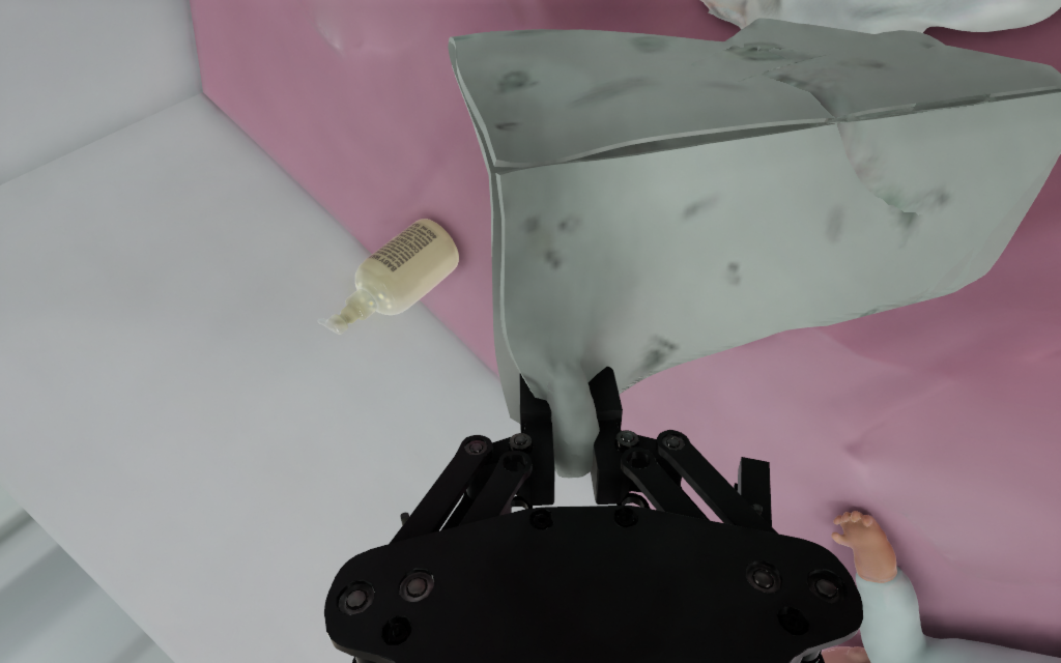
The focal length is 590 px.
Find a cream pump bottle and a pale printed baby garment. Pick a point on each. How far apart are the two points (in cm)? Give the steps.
Cream pump bottle: at (404, 268), depth: about 65.7 cm
Pale printed baby garment: at (793, 173), depth: about 15.9 cm
Gap across the image: about 21.3 cm
Depth gap = 65.7 - 15.9 = 49.8 cm
Total distance = sqrt(gap across the image^2 + depth gap^2) = sqrt(21.3^2 + 49.8^2) = 54.2 cm
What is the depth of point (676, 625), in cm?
9.6
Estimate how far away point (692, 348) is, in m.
0.18
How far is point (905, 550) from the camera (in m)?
0.55
